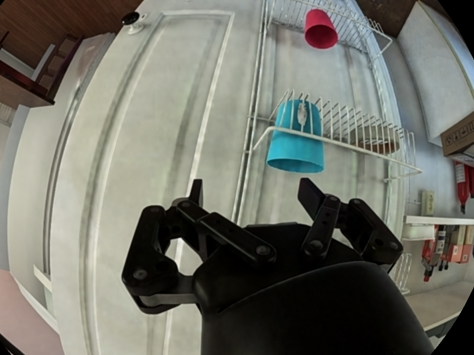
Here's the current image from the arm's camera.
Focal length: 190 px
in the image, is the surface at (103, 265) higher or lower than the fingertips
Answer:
In the image, the surface at (103, 265) appears lower than the fingertips.
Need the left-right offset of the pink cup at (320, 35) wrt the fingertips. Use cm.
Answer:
22.2 cm to the right, more or less.
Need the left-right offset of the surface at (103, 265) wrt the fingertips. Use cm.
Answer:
25.7 cm to the left, more or less.
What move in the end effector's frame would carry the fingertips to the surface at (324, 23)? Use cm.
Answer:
You'd move 18.9 cm to the right, 25.2 cm up and 19.8 cm forward.
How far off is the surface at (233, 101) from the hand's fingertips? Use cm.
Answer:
Something like 21.6 cm.
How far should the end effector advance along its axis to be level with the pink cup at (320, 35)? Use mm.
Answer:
272 mm in the pointing direction.
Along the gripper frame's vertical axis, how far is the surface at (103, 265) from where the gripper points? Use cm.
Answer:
Go 21.0 cm down.
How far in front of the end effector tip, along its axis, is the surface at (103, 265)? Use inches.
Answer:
Looks like 2.2 in.
